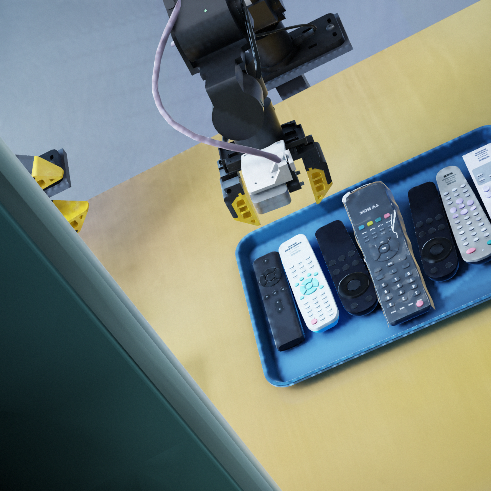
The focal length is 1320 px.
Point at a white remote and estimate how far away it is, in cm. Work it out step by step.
Position in the image: (298, 269)
Endpoints: (292, 290), (325, 277)
Apparent span = sqrt((325 - 292)^2 + (290 - 277)^2) = 35 px
Physical span: about 4.3 cm
Depth = focal length * physical span / apparent span = 1320 * 4.3 / 35 = 162.2 cm
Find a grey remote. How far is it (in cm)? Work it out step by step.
Position in the image: (472, 246)
Endpoints: (448, 220), (482, 209)
Apparent span = sqrt((482 - 448)^2 + (220 - 209)^2) = 36 px
Physical span: about 4.1 cm
Depth = focal length * physical span / apparent span = 1320 * 4.1 / 36 = 150.3 cm
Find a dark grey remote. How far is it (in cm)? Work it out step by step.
Position in the image: (382, 237)
Endpoints: (364, 261), (411, 244)
Apparent span = sqrt((411 - 364)^2 + (261 - 244)^2) = 50 px
Physical span: about 5.8 cm
Depth = focal length * physical span / apparent span = 1320 * 5.8 / 50 = 153.1 cm
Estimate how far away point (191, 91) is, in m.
3.253
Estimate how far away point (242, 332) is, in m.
1.611
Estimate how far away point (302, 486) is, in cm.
143.1
